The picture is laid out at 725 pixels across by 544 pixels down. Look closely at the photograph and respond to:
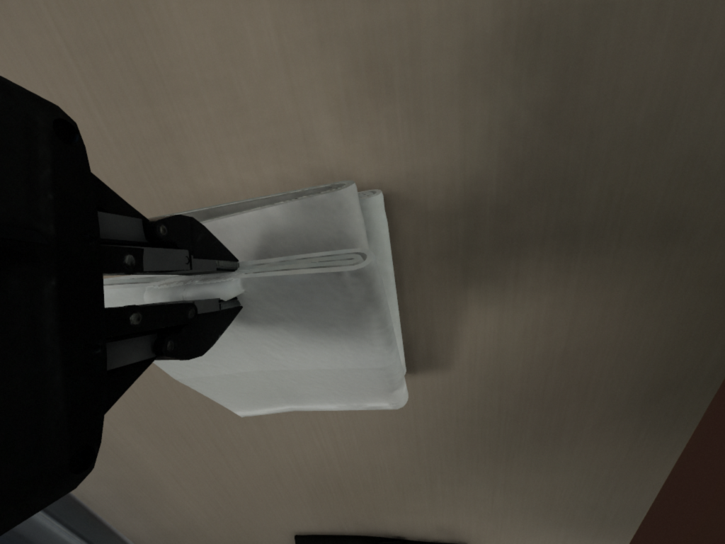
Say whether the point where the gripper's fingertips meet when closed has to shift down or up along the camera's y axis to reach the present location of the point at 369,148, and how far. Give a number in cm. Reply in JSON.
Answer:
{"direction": "up", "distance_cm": 9.3}

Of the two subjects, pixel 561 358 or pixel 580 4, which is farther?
pixel 561 358

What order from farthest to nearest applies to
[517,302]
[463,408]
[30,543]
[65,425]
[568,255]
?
[30,543]
[463,408]
[517,302]
[568,255]
[65,425]

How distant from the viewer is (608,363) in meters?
0.293

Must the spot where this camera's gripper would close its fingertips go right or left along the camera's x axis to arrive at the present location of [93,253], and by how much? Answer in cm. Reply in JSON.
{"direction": "right", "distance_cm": 1.7}

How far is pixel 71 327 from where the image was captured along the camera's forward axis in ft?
0.205

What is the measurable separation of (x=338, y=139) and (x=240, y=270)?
0.115 meters

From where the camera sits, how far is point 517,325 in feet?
0.906

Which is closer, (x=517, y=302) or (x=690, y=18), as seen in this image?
(x=690, y=18)

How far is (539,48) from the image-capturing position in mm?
177

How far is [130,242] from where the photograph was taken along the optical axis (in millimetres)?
103

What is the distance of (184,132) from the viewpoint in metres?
0.210

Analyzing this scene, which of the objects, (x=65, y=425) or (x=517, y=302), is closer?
(x=65, y=425)

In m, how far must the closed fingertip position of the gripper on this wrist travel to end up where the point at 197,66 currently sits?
0.144

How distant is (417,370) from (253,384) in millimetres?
168

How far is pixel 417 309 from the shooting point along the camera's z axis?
0.898 ft

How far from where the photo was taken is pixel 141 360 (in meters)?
0.100

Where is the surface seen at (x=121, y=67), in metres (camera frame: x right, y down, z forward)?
(-0.155, -0.132, 0.193)

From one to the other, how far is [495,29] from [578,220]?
0.469 ft

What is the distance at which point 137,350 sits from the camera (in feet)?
0.324

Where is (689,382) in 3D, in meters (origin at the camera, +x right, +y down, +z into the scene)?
(0.327, 0.110, 0.299)

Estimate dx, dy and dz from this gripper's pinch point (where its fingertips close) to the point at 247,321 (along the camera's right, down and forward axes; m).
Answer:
(0.015, 0.021, 0.009)

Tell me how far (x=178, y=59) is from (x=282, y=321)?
179 mm

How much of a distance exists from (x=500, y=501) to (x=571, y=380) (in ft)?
0.830

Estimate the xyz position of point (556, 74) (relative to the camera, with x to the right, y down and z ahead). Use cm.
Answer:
(11.8, -12.0, 18.2)

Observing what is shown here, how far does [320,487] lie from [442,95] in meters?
0.508

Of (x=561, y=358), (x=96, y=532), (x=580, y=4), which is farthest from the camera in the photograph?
(x=96, y=532)
